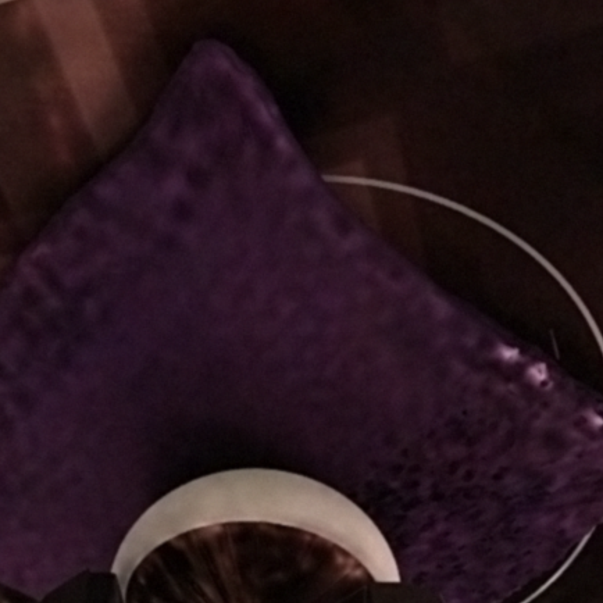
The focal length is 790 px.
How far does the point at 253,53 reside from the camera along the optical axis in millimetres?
113

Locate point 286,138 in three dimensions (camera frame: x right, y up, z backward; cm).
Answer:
(-0.2, 2.2, -10.8)

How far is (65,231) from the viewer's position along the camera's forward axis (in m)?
0.12

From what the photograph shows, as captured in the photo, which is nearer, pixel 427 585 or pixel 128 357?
pixel 128 357

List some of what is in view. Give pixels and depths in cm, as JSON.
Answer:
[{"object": "purple towel", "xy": [334, 359], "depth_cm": 12.2}]

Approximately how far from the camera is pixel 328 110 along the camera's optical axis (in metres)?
0.12

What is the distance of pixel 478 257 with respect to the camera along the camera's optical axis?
4.86 inches

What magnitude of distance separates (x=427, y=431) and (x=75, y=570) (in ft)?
0.23

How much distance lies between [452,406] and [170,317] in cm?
4.7

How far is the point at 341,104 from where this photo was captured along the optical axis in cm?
11.5

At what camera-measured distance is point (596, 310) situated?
126mm

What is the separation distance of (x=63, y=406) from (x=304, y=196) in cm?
5.3

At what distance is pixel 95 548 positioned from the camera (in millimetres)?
142

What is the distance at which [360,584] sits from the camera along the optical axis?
116 millimetres

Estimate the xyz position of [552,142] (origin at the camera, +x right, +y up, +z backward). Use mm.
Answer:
(36, 23, -115)

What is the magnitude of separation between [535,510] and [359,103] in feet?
0.25

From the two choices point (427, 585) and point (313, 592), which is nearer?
point (313, 592)
